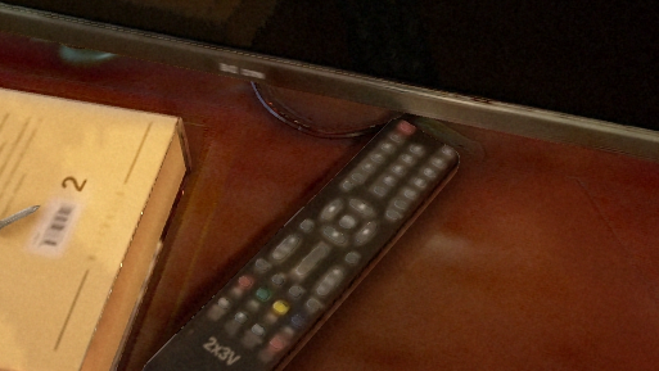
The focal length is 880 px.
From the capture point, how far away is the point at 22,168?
0.45 meters

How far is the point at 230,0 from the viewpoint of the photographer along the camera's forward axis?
44.2 cm

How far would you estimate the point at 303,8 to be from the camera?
17.05 inches

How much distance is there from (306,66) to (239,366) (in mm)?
157

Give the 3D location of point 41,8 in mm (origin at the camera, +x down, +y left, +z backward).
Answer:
(-100, 162, -485)

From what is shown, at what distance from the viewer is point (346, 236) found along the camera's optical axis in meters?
0.46

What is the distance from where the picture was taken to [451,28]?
41.9cm

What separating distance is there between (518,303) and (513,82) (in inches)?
4.40

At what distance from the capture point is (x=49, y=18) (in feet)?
1.59

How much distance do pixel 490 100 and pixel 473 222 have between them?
7.3cm

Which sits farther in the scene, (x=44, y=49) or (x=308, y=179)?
(x=44, y=49)

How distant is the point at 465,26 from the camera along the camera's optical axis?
41.5 centimetres

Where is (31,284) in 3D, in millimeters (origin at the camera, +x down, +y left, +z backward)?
(47, 140, -410)

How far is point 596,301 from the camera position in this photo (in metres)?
0.46

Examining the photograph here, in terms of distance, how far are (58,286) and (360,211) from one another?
158 millimetres

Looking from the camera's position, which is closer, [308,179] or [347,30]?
[347,30]

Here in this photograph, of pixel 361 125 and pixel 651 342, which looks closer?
pixel 651 342
